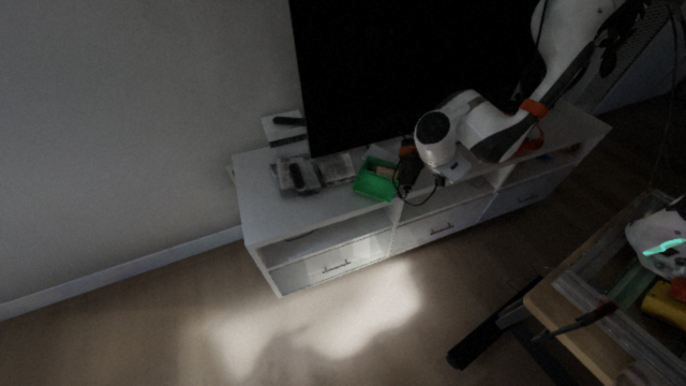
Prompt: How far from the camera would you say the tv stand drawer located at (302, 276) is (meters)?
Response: 1.101

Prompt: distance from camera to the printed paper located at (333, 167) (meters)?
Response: 0.969

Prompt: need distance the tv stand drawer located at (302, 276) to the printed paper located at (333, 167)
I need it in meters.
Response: 0.495

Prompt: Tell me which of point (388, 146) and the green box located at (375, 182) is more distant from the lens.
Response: point (388, 146)

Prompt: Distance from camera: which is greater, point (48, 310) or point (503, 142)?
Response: point (48, 310)

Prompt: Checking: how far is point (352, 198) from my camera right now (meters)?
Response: 0.902

